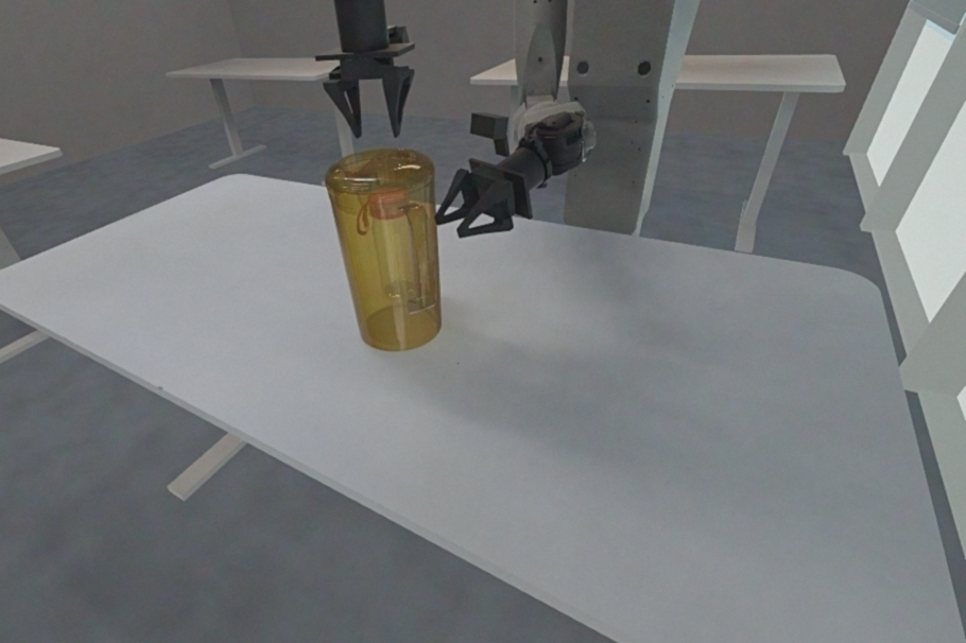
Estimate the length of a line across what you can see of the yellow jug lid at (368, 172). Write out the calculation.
True size: about 14.4 cm
Edge pixels: (324, 177), (434, 165)
Apparent size = sqrt((434 - 324)^2 + (177 - 165)^2) = 111 px
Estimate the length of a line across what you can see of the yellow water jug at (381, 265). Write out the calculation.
True size: about 13.9 cm
Edge pixels: (345, 270), (439, 259)
Apparent size = sqrt((439 - 345)^2 + (270 - 259)^2) = 95 px
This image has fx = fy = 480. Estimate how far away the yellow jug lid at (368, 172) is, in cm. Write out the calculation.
Depth = focal length * true size / apparent size = 480 * 14.4 / 111 = 62.3 cm
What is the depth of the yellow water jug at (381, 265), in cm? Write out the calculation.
Depth = focal length * true size / apparent size = 480 * 13.9 / 95 = 70.2 cm
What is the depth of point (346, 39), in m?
0.543
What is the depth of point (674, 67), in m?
1.049
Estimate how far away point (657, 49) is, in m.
0.913
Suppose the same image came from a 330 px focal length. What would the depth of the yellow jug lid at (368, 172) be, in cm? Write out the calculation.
Depth = focal length * true size / apparent size = 330 * 14.4 / 111 = 42.8 cm
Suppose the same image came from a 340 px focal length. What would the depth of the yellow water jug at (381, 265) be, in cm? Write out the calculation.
Depth = focal length * true size / apparent size = 340 * 13.9 / 95 = 49.7 cm
